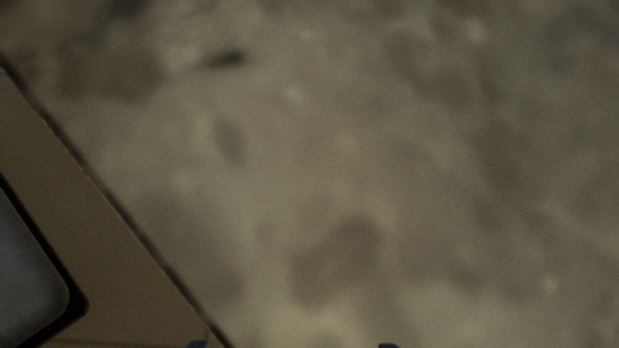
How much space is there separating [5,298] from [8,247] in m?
0.075

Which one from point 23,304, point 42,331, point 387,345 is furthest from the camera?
point 42,331

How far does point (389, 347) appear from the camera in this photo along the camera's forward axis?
108mm

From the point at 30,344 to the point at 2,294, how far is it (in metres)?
0.119

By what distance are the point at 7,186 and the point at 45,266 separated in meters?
0.192

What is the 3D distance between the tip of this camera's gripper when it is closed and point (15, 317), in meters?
0.983

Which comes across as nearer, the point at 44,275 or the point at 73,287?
the point at 44,275

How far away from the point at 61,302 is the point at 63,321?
0.075m

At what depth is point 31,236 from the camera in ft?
3.434

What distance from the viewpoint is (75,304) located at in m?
1.079

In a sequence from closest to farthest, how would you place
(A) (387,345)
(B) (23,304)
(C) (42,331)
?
1. (A) (387,345)
2. (B) (23,304)
3. (C) (42,331)

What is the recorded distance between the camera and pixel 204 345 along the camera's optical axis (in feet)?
0.349

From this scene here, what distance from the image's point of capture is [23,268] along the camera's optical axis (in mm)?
1002

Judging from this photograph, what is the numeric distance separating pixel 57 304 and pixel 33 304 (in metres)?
0.035

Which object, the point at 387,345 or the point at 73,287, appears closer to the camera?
the point at 387,345

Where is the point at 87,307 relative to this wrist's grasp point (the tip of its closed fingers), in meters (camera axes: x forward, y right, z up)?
(0.998, -0.364, -0.188)

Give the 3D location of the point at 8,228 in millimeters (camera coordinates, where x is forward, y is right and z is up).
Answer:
(1019, -456, -83)

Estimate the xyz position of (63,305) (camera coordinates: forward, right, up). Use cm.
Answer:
(102.5, -37.5, -20.1)

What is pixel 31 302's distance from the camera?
3.246 ft

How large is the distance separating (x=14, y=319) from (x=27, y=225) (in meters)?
0.181

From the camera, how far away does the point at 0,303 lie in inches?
38.70

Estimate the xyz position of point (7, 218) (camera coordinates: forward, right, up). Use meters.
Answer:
(1.028, -0.462, -0.069)

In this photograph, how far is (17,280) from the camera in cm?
99.4

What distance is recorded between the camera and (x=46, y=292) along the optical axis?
100.0 cm
